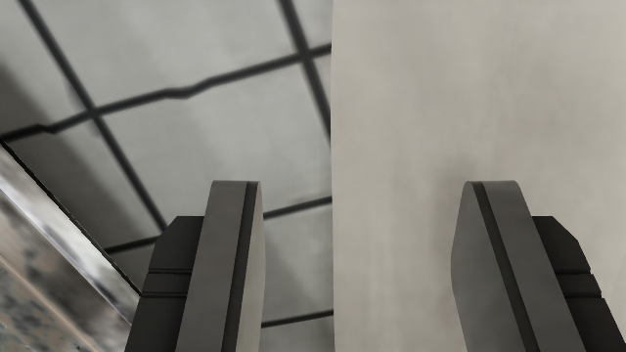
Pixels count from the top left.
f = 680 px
### Kindly provide the distance between the spot at x=338, y=50 and the spot at x=112, y=0. [mm]
44

### Find which of the spot at x=50, y=283 and the spot at x=362, y=107 lies farther from the camera.
spot at x=50, y=283

### Work out how far the spot at x=338, y=50 is from the camera's viewpoint. [mm]
133

### the depth at the spot at x=325, y=93? [mm]
140

### Depth to the spot at x=60, y=2, please. [mm]
130

### Estimate the camera's range to the spot at x=297, y=147. [mm]
149

### How far away from the viewer does the spot at x=112, y=0 sit? [mm]
129

